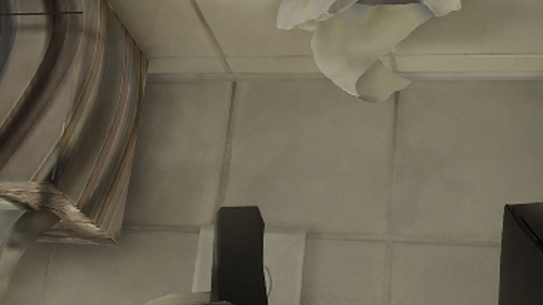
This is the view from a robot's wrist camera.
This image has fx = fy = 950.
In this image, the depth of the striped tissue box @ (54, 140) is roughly 515mm.
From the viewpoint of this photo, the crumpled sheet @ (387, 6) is 528mm away.
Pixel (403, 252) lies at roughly 581mm from the camera.
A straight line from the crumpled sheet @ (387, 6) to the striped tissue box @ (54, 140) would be 198mm long.
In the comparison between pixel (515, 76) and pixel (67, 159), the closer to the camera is pixel (67, 159).
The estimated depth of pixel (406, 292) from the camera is 571mm.
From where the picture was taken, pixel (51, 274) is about 625mm away.
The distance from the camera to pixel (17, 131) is 523mm.
